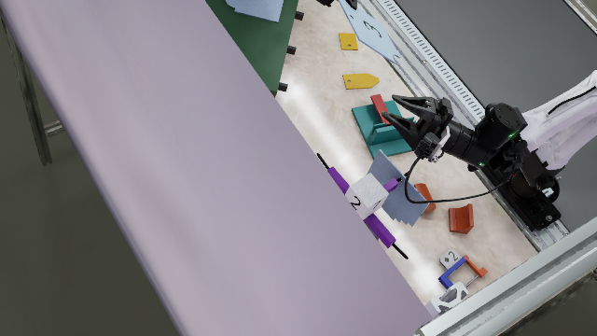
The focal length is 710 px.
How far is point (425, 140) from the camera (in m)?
1.159
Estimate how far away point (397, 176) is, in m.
1.369
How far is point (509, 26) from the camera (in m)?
1.869
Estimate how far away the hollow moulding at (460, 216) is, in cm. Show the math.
True span ≈ 5.8 cm
Opposite edges: (460, 207), (461, 233)
Span in pixels = √((461 − 460)² + (233 − 207)²) = 26 px
Depth = focal length × true span / span in pixels = 710 × 5.8 / 26 = 158.4 cm
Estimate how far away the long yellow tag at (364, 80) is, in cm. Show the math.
True span ≈ 8.6 cm
Opposite edges: (344, 82), (378, 80)
Span in pixels = √((378 − 344)² + (82 − 80)²) = 34 px
Depth = focal length × true span / span in pixels = 710 × 8.6 / 34 = 179.6 cm
